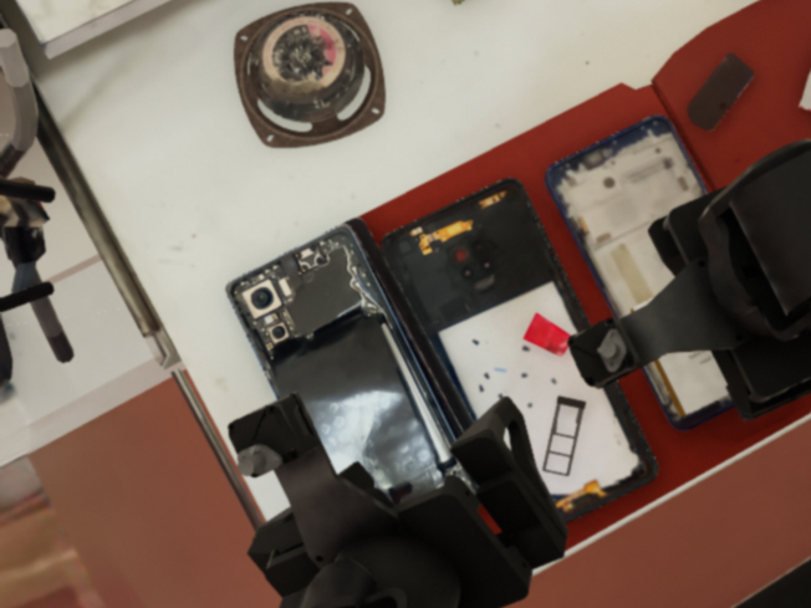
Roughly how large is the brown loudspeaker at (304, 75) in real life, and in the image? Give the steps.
Physical span ≈ 7.9 cm
Opposite edges: (239, 92), (380, 57)
Span in the image = √((380 - 239)² + (92 - 57)²) = 145 px
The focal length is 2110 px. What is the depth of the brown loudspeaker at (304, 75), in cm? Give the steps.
Depth = focal length · physical span / span in the image = 2110 · 7.9 / 145 = 115.0 cm
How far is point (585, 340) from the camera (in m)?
0.985
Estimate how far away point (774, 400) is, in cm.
102.4
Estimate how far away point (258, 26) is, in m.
1.158
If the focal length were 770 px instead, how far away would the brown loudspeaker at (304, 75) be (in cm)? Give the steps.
Depth = focal length · physical span / span in the image = 770 · 7.9 / 145 = 42.0 cm
